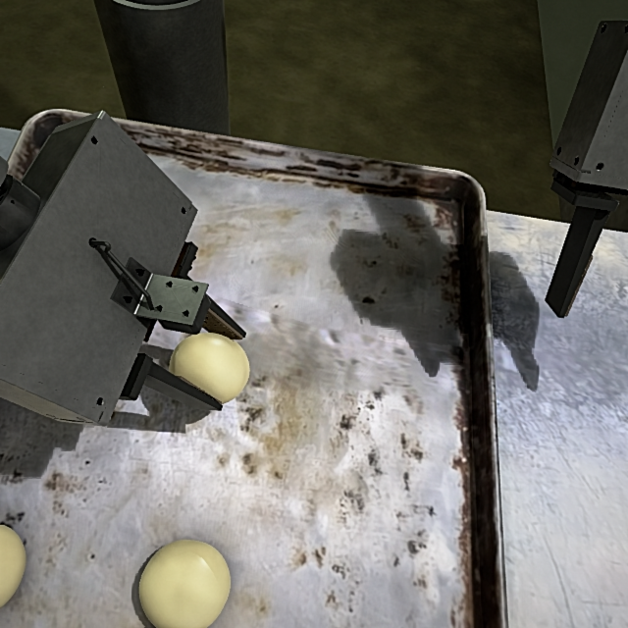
nearer the camera? the point at 46,12 or the dough ball at 171,580
Reply in plain English.

That would be the dough ball at 171,580.

quick check: the point at 415,624 or the point at 373,390 closer to cam? Reply in plain English.

Looks like the point at 415,624.

depth check: the point at 292,337 vs the point at 348,82, which is farther
Reply in plain English.

The point at 348,82 sits farther back.

Between the point at 110,349 and the point at 339,127, how much farther out is the latter? Reply in plain English.

About 141.9 cm further away.

